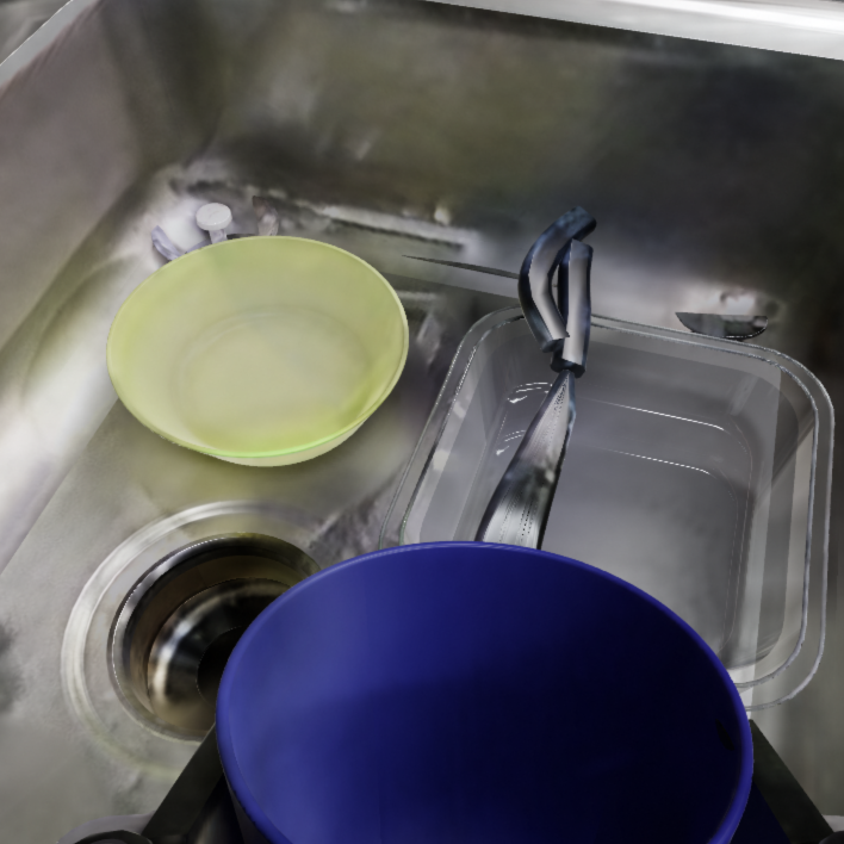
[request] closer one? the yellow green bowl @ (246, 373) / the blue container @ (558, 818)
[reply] The blue container.
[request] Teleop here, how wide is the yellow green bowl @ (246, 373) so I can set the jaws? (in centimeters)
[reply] About 12.7cm.
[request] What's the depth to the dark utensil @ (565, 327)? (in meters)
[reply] About 0.340m.
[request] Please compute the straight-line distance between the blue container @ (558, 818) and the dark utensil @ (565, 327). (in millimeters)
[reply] About 196mm.
